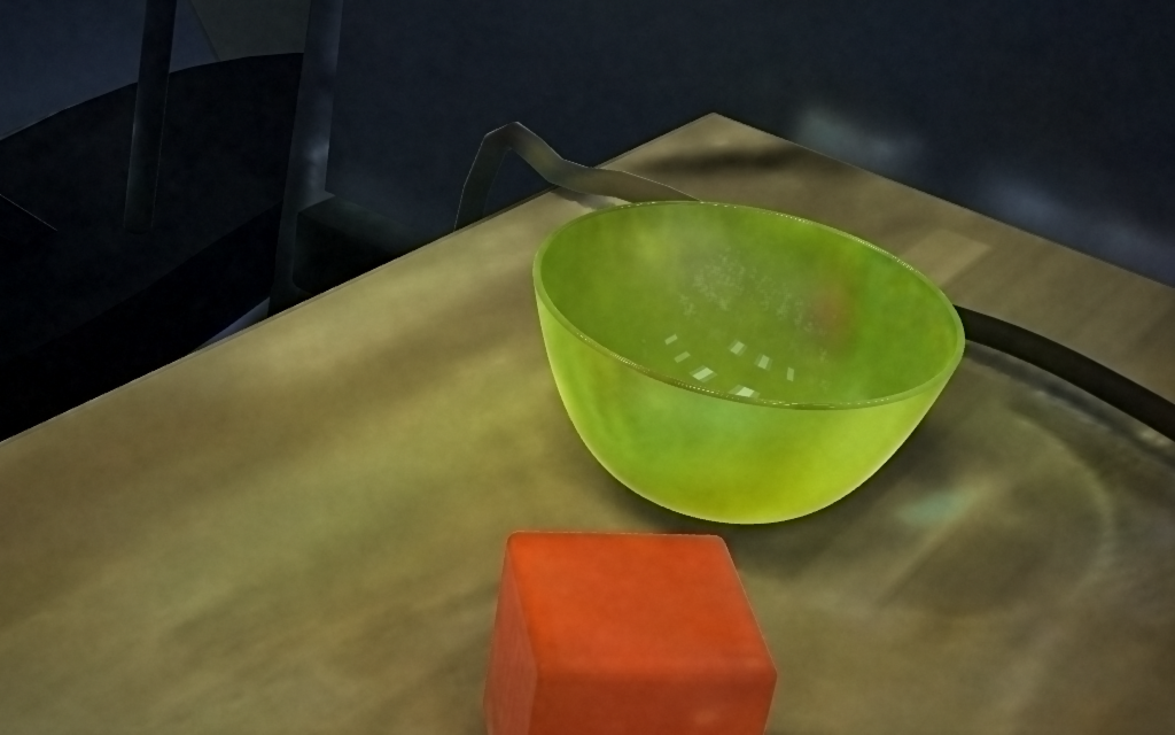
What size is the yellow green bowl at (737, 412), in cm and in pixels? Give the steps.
Actual size ≈ 10.6 cm
Edges: (539, 315), (926, 412)
Size in pixels = √((926 - 539)² + (412 - 315)²) = 399 px
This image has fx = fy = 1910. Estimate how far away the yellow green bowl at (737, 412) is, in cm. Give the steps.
Distance = focal length × actual size / size in pixels = 1910 × 10.6 / 399 = 50.7 cm
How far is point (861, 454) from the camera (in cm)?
50.7
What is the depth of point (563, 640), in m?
0.40
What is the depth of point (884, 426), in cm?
50.2
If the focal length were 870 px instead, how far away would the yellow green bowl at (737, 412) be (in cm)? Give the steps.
Distance = focal length × actual size / size in pixels = 870 × 10.6 / 399 = 23.1 cm
